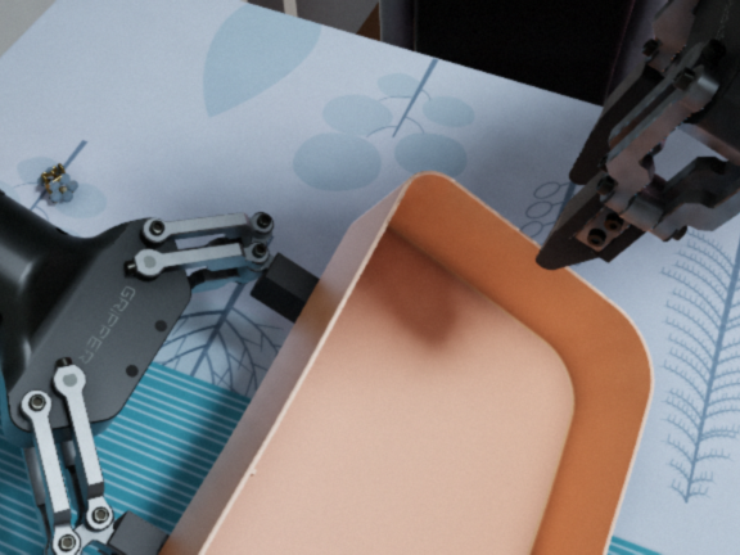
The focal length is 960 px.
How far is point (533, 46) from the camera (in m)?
0.716
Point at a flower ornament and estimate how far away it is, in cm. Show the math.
Pixel: (54, 188)
Opposite edges: (45, 169), (71, 200)
Apparent size = sqrt((71 - 45)**2 + (200 - 169)**2) = 40 px
True size ~ 2.0 cm
Depth = focal length * true size / apparent size = 960 * 2.0 / 40 = 48.0 cm
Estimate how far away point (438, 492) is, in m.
0.369
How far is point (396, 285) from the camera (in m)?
0.393
